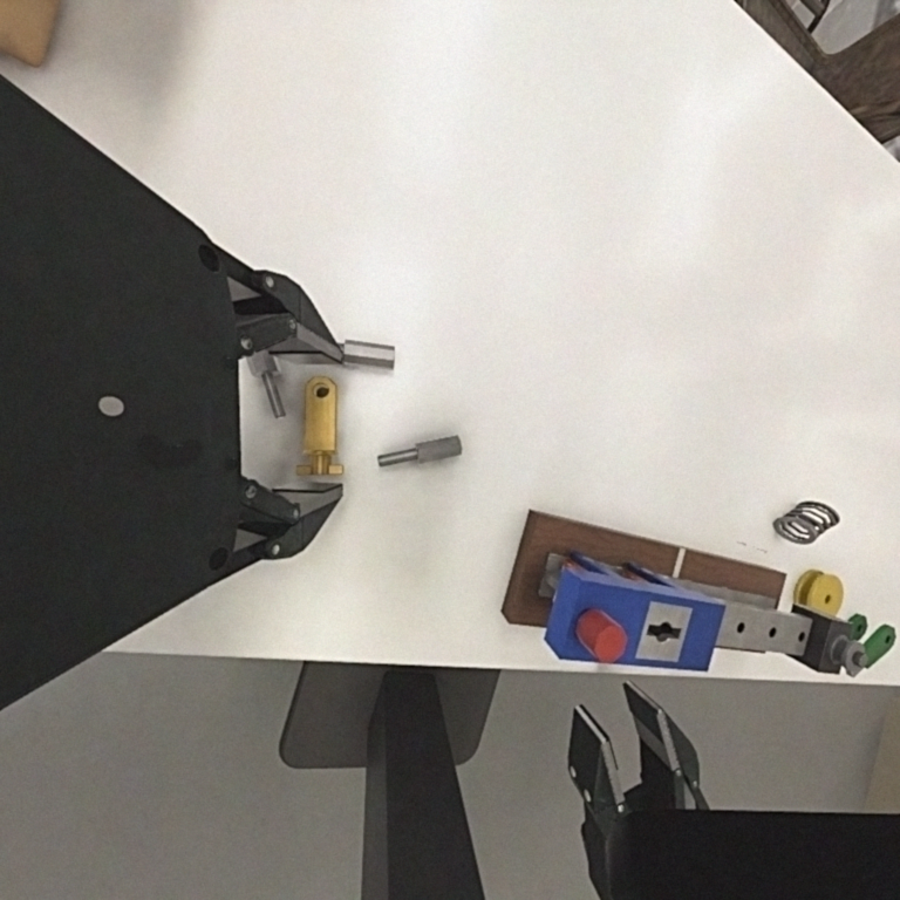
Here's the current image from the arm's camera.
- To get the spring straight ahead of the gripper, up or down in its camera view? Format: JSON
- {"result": "down"}
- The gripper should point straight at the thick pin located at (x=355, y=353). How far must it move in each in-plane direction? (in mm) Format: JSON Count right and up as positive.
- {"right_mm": 14, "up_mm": 43}
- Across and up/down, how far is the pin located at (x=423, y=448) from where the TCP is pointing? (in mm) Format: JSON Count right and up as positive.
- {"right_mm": 52, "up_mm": -15}
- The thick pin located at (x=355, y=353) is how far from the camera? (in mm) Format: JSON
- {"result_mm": 165}
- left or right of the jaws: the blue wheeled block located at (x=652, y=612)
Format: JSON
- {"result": "right"}
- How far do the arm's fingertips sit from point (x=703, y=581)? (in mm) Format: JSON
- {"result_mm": 342}
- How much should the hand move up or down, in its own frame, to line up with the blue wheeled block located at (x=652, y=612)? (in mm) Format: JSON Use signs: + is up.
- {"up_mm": -108}
